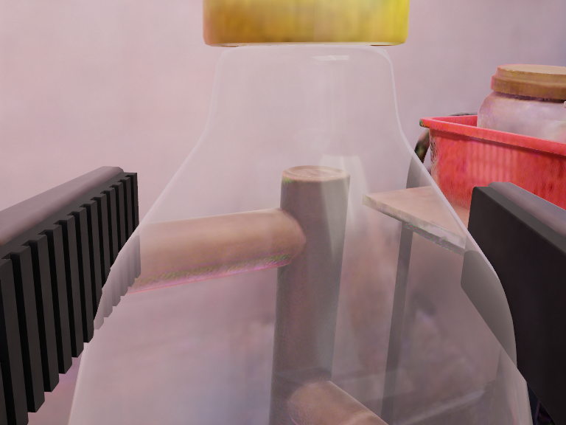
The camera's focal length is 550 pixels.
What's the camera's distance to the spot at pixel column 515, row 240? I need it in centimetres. roughly 8.1cm
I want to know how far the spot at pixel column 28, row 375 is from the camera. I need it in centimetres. roughly 6.4cm
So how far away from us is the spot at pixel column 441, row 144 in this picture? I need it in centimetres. roughly 52.9cm
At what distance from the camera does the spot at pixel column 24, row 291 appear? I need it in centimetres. roughly 6.2cm
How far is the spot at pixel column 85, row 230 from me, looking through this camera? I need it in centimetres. roughly 7.9cm
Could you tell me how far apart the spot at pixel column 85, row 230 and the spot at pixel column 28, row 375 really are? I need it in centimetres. roughly 2.2cm
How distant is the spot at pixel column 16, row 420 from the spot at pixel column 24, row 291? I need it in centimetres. roughly 1.4cm
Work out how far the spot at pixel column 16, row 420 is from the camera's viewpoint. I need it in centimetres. roughly 6.1cm
